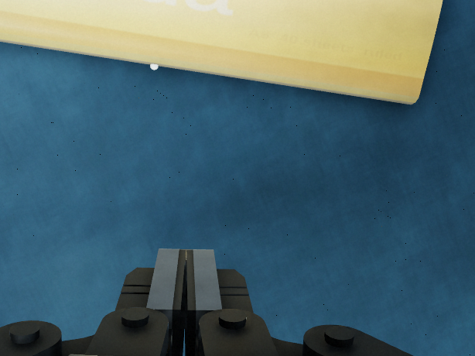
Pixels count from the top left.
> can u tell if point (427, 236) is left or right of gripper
It's right for point (427, 236).
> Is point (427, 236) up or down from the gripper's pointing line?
For pointing at point (427, 236), the required vertical shift in the gripper's frame is down.
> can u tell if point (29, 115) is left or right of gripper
It's left for point (29, 115).
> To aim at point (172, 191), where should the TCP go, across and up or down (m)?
0.006 m left and 0.001 m up to line up with point (172, 191).
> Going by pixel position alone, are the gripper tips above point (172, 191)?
No.
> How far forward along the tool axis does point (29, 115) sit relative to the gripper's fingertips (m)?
0.090 m along the approach axis.
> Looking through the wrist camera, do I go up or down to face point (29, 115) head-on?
Up, in its own frame.
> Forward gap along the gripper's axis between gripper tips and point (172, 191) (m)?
I'd say 0.094 m.
